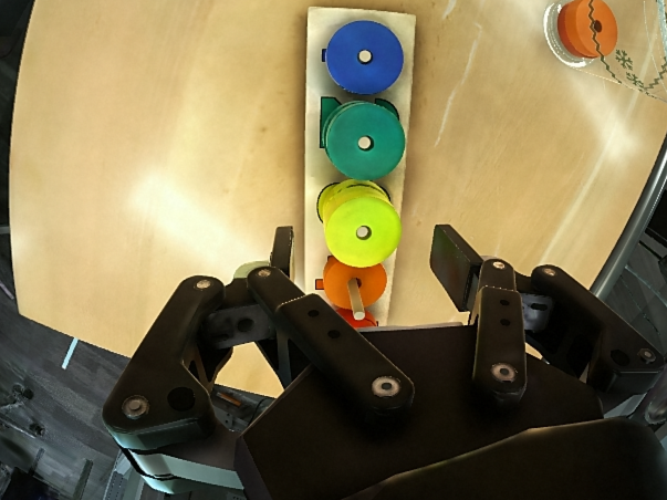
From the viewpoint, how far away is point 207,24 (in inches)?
6.26

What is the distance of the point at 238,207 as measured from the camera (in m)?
0.206

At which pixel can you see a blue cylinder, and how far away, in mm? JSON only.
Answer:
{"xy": [382, 41], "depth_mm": 152}

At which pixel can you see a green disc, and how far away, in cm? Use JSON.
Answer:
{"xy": [356, 157], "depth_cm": 16.6}

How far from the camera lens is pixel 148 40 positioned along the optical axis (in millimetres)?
158

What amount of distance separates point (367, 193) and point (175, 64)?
124 mm

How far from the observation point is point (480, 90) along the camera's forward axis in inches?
7.28

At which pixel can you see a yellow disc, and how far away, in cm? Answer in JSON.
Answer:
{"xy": [379, 224], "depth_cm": 17.1}

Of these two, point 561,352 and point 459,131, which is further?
point 459,131

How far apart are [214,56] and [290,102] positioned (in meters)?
0.048

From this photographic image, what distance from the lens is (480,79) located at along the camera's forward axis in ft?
0.597

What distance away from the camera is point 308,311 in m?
0.086

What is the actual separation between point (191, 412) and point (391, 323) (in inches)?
8.01

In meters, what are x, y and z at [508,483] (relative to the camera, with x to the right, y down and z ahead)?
(0.017, 0.023, 0.028)

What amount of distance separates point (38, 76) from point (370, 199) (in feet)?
0.698

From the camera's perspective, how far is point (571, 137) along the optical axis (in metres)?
0.200

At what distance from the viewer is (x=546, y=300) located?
110 mm

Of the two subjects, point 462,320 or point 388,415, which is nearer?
point 388,415

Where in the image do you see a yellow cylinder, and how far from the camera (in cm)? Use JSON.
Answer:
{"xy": [355, 183], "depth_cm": 18.4}

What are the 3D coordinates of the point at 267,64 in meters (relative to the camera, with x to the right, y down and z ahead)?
(-0.034, -0.096, 0.172)

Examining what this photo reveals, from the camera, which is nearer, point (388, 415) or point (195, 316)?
point (388, 415)
